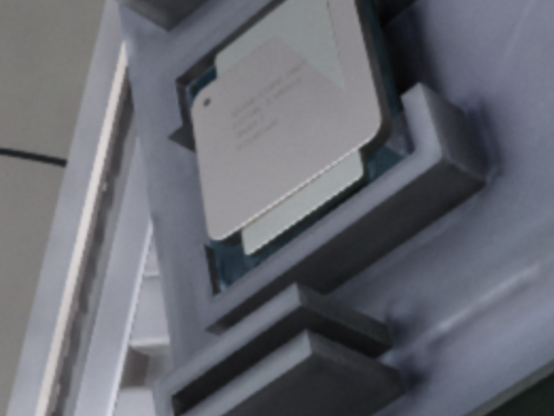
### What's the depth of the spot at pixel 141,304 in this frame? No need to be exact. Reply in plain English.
It's 32 cm away.

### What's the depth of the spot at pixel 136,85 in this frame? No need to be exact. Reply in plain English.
It's 34 cm away.

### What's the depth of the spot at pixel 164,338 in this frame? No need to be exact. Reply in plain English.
It's 32 cm away.

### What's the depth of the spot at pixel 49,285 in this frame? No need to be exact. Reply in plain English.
It's 35 cm away.

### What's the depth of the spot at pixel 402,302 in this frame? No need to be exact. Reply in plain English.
It's 26 cm away.

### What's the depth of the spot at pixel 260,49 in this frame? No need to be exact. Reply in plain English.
It's 29 cm away.

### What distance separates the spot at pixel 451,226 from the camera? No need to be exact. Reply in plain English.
Approximately 26 cm.

